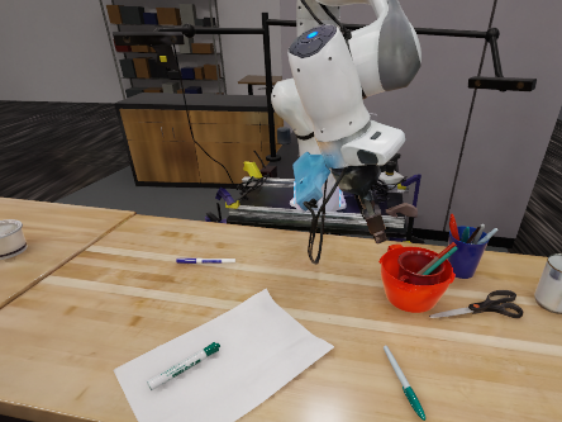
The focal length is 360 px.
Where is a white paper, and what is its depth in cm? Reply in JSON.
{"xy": [203, 399], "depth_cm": 53.7}
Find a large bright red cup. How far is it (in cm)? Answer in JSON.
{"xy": [412, 297], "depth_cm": 66.6}
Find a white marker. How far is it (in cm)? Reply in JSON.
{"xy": [176, 370], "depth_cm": 56.4}
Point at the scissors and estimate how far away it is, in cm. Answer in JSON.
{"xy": [484, 306], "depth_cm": 70.5}
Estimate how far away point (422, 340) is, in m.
0.646
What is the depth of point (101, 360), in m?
0.599
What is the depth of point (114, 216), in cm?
104.8
